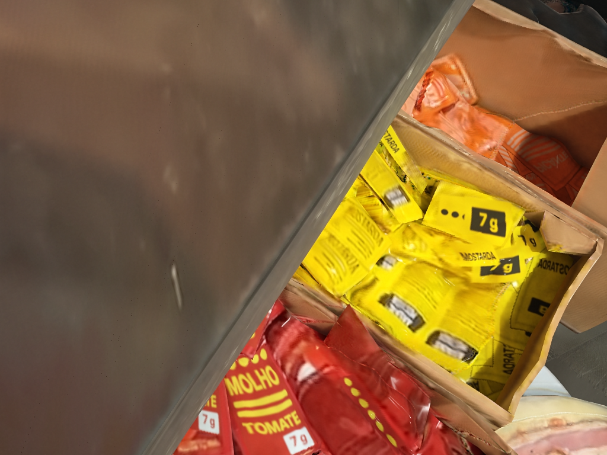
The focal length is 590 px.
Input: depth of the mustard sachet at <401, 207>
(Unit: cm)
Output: The mustard sachet at <401, 207> sits about 33.3 centimetres away.
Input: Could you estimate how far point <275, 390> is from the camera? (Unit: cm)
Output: Its depth is about 28.4 centimetres.
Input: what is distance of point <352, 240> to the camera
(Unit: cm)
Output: The camera is 31.9 centimetres from point <352, 240>.
